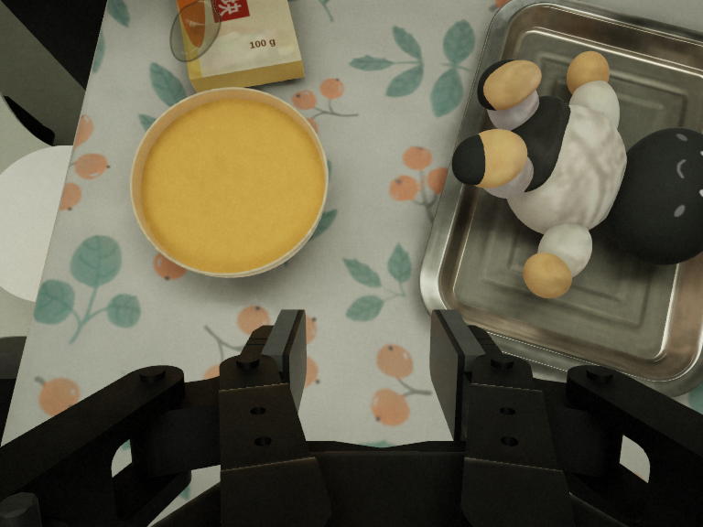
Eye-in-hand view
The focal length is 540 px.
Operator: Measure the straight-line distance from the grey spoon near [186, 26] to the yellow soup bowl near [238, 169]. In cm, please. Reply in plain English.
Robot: My estimate is 11.4 centimeters.
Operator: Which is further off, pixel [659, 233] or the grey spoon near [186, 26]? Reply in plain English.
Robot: Probably the grey spoon near [186, 26].
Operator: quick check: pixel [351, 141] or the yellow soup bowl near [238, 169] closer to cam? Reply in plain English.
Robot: The yellow soup bowl near [238, 169].
